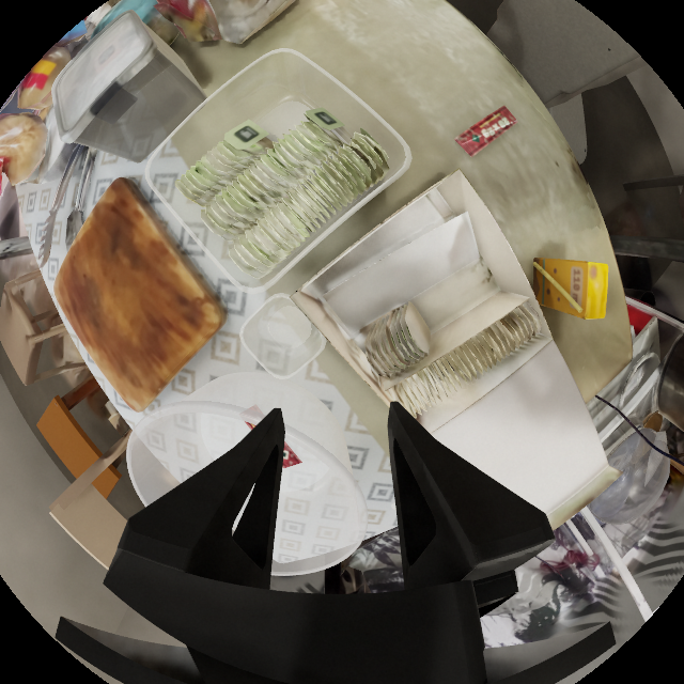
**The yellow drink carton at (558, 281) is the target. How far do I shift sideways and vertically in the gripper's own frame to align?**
Move 20.3 centimetres right and 2.7 centimetres up.

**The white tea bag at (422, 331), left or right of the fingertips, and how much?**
Probably 7.3 centimetres right.

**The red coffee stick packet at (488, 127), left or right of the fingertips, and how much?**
Probably 15.1 centimetres right.

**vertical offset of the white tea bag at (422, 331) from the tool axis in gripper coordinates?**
It's 3.0 centimetres down in the gripper's frame.

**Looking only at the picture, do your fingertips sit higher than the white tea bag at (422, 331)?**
No.

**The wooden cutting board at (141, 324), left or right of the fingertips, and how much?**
Probably 20.5 centimetres left.

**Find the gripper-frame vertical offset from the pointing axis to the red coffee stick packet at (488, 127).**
You'd move 16.6 centimetres up.

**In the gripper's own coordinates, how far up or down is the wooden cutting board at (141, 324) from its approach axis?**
Move 2.5 centimetres down.

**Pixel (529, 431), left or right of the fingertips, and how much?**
Probably 17.0 centimetres right.

